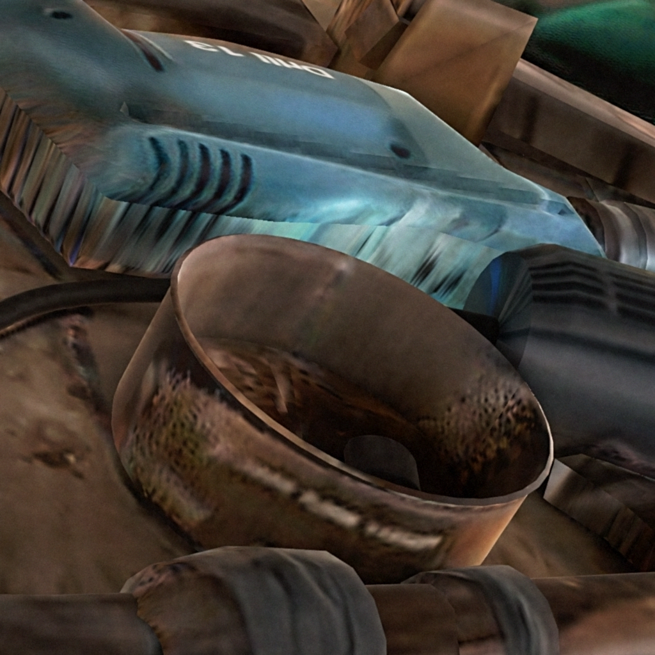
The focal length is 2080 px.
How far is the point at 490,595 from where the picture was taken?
Approx. 49.0 cm
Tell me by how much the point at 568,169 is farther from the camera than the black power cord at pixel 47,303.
Approx. 26.5 cm
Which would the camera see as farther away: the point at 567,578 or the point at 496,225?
The point at 496,225
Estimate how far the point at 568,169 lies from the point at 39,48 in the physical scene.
Approx. 29.9 cm
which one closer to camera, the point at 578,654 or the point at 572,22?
The point at 578,654
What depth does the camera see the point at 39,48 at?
Approx. 58.6 cm
